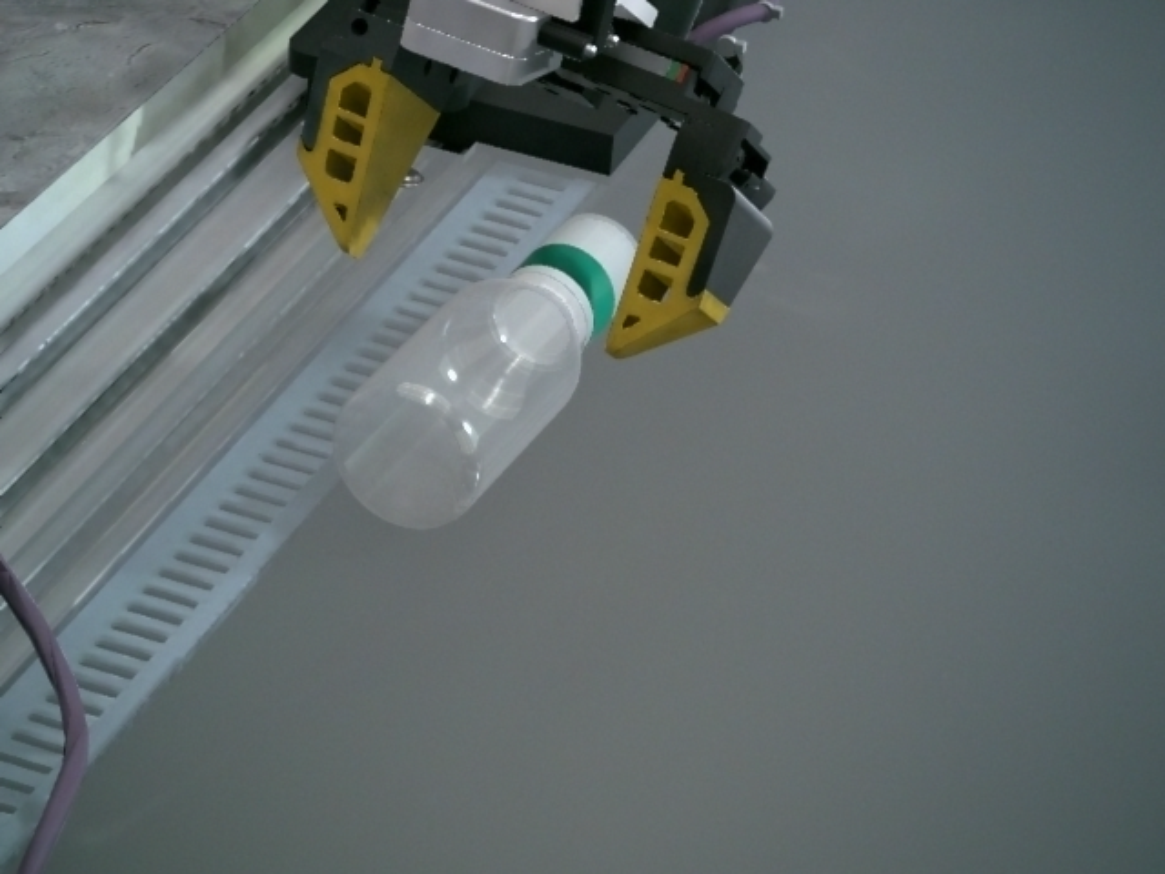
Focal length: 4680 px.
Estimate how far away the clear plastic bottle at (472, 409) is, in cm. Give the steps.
Real span ≈ 5.0 cm
Endpoints: (405, 342), (517, 455)
Apparent span = sqrt((517 - 405)^2 + (455 - 342)^2) = 159 px
Depth = focal length * real span / apparent span = 4680 * 5.0 / 159 = 147.2 cm
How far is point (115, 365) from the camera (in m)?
1.549
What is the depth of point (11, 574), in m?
1.327
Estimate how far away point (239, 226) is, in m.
1.637
